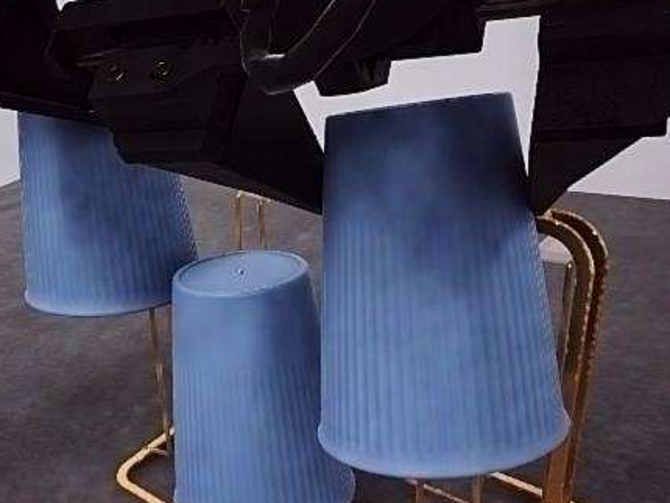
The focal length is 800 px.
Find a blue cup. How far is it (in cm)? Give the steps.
Location: (421, 296)
Edge pixels: (399, 104), (450, 477)
Span in the image = √((450 − 399)² + (477 − 104)²) = 376 px
Physical span ≈ 10.8 cm
Depth = focal length × physical span ÷ span in the image = 800 × 10.8 ÷ 376 = 23.0 cm
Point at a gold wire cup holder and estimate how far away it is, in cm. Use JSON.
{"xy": [580, 239], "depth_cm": 26.8}
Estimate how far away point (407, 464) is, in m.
0.242
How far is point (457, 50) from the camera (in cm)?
18.7
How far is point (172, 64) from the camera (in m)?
0.200
